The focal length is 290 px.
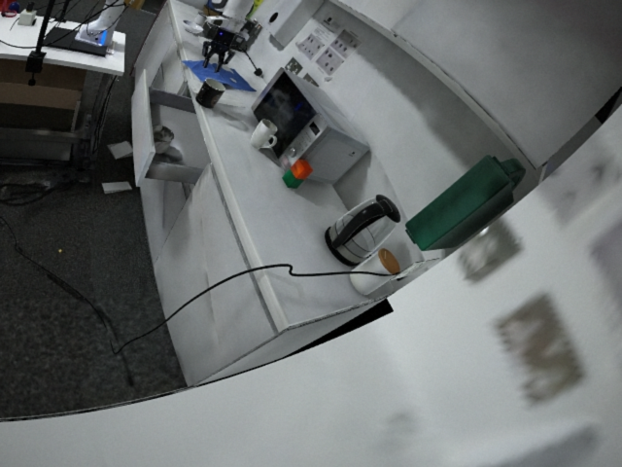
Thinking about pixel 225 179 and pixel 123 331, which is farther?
pixel 123 331

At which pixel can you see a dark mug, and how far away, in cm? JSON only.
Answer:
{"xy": [213, 95], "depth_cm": 96.4}

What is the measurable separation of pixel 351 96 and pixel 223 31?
0.647 meters

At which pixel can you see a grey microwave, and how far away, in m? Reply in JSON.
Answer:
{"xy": [306, 114], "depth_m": 0.983}

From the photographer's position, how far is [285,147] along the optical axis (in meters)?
1.051

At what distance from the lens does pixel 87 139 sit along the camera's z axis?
57.19 inches

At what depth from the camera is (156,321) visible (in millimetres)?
1256

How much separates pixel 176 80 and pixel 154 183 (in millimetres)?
548

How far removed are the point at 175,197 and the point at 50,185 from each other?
3.124 feet

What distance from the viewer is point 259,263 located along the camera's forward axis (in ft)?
2.347

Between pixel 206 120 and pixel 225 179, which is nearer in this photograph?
pixel 225 179

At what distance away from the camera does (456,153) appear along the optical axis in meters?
0.924

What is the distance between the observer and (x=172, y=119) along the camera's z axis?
1.149 metres

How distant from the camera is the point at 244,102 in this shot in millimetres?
1253

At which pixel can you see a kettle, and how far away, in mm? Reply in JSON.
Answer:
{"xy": [362, 242], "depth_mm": 899}

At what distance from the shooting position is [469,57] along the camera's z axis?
1.966 ft

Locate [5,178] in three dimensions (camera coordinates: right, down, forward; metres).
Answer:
(-1.720, -0.309, 0.953)

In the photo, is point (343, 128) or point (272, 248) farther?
point (343, 128)

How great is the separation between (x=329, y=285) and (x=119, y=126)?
2061 millimetres

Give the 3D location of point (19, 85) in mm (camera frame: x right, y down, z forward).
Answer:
(-1371, -698, 731)
